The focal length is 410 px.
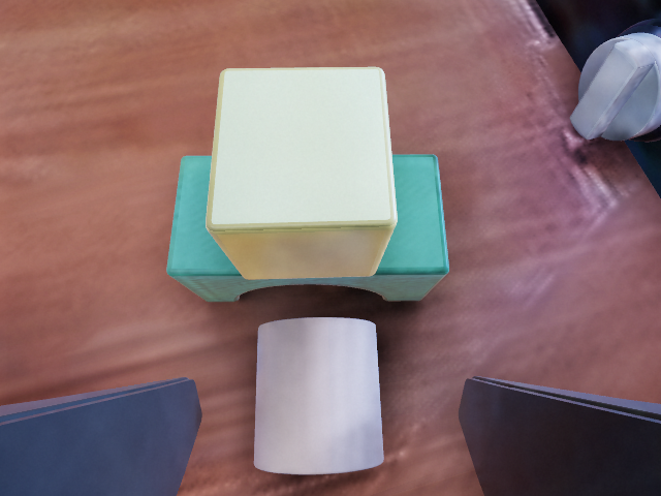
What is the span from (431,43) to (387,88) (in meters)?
0.03

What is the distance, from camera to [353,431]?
3.21 inches

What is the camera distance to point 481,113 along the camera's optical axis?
0.454ft

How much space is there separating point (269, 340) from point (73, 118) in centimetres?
10.9

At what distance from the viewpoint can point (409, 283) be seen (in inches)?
3.80

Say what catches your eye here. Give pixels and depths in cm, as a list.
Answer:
- stove knob [607, 84]: 11.6 cm
- yellow cube [279, 217]: 6.1 cm
- cream cylinder [294, 382]: 8.3 cm

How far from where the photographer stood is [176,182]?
130mm

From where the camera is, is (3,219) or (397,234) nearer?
(397,234)

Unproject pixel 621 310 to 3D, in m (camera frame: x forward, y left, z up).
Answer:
(0.116, -0.083, -0.018)

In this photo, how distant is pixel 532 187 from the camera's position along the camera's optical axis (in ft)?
0.42

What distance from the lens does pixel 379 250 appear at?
7.1 centimetres

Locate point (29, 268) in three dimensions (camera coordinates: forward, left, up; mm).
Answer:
(121, 89, -6)

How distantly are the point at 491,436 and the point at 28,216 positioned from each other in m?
0.14

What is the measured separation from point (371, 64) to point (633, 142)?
89 millimetres

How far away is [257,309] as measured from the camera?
117mm

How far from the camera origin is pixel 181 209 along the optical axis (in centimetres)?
9.3

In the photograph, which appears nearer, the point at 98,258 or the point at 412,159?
the point at 412,159

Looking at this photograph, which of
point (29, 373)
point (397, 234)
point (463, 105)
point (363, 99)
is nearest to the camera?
point (363, 99)
